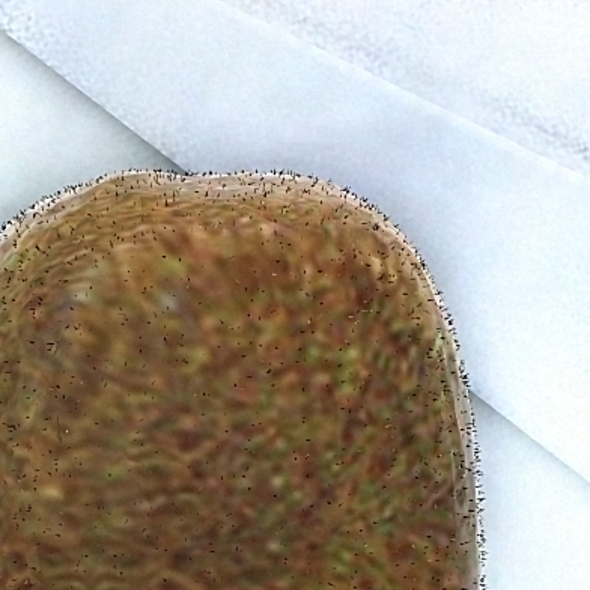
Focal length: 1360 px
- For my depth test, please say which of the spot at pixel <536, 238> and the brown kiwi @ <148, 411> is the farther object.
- the spot at pixel <536, 238>
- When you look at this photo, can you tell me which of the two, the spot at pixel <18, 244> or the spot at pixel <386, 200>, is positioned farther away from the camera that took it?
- the spot at pixel <386, 200>
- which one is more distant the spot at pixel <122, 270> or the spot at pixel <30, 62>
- the spot at pixel <30, 62>
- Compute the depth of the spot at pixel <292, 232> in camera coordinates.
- ~11.3 centimetres
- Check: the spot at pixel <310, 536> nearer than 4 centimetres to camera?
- no
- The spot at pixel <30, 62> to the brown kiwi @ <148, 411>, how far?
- ~6.9 centimetres
